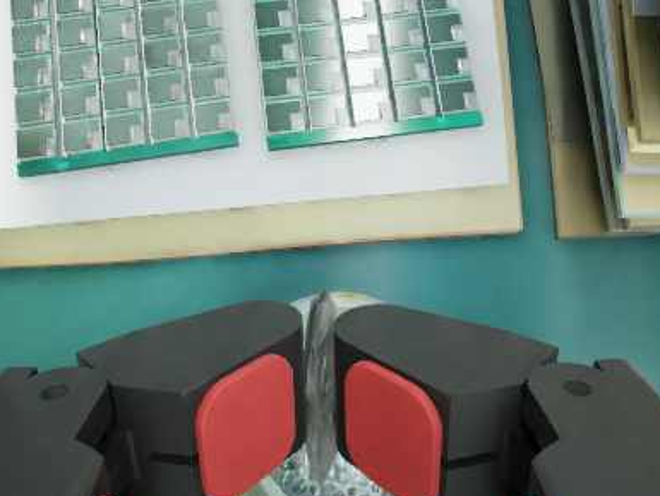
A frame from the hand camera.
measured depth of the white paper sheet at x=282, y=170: 30.0 centimeters.
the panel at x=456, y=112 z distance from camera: 29.9 centimeters.
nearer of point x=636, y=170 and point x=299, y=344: Point x=299, y=344.
